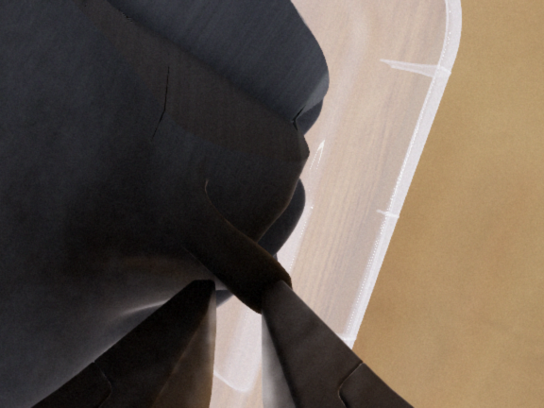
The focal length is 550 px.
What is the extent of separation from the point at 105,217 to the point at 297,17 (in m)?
0.06

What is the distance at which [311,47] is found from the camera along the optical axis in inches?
4.99

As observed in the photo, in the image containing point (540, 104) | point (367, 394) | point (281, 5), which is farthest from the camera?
point (540, 104)

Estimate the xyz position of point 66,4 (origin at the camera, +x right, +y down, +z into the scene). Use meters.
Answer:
(-0.037, -0.036, 0.099)

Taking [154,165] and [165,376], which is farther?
[154,165]

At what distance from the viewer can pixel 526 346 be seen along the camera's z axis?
312 mm

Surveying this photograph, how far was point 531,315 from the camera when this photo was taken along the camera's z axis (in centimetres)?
31.4

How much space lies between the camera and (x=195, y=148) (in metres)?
0.10

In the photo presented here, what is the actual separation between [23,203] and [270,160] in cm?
4.9

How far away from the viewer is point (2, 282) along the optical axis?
11.0 cm

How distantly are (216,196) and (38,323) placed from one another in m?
0.05

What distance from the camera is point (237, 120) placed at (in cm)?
11.4

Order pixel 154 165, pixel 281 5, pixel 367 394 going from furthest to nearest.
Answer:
pixel 281 5 → pixel 154 165 → pixel 367 394

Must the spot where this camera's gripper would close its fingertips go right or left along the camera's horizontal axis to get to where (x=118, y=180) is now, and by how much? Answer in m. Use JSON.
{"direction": "left", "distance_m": 0.021}

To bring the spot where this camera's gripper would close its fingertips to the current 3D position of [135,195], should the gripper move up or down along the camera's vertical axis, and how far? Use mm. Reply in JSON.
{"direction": "up", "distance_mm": 21}

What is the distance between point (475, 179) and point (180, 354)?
0.32 meters

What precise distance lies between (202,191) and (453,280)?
0.942 feet

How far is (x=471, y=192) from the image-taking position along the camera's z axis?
35.6 centimetres

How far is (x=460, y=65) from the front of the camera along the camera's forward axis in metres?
0.38

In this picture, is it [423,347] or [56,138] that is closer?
[56,138]

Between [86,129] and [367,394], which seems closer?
[367,394]

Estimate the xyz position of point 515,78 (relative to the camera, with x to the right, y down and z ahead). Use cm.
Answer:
(15.3, -7.9, 35.1)

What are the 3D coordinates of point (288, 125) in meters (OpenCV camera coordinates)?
(0.004, -0.019, 0.132)

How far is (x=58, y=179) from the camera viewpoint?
0.10 m

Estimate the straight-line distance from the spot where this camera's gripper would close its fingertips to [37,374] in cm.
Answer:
5.3

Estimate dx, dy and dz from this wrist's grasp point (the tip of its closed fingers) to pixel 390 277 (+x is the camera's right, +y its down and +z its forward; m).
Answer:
(0.090, 0.031, 0.281)

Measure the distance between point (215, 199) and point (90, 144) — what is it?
0.083ft
